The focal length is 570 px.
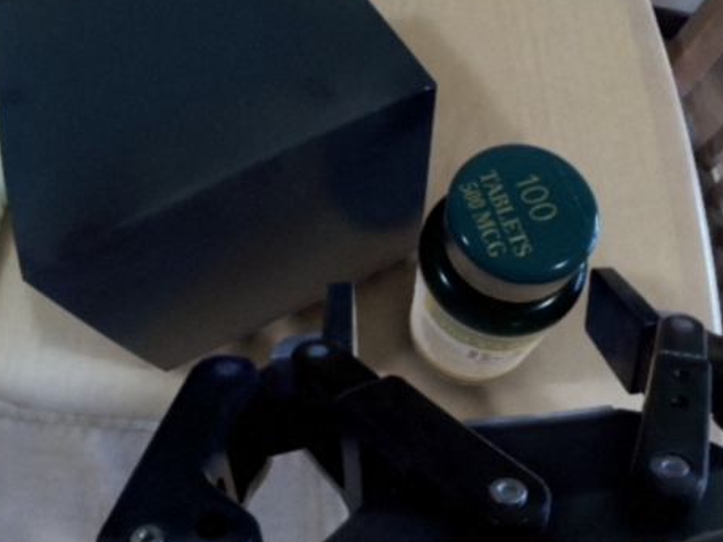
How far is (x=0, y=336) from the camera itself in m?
0.237

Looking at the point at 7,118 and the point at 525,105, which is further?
the point at 525,105

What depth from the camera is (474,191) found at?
13.8 cm

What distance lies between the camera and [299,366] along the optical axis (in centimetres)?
11.5

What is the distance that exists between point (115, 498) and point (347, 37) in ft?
0.610

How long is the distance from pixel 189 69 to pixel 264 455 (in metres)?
0.105

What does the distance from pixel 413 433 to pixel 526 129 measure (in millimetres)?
216

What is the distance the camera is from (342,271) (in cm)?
22.1

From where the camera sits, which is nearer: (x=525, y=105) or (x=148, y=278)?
(x=148, y=278)

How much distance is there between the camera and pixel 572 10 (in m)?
0.298

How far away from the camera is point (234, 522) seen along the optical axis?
0.075 metres

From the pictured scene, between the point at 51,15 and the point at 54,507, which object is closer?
the point at 51,15

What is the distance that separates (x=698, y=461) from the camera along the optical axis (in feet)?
0.234

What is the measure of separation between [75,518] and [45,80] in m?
0.168

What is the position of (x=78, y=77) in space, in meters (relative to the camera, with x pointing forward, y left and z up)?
(0.151, 0.086, 0.057)

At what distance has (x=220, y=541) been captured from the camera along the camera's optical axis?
71 mm

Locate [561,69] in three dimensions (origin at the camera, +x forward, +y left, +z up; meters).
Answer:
(0.281, -0.108, 0.107)
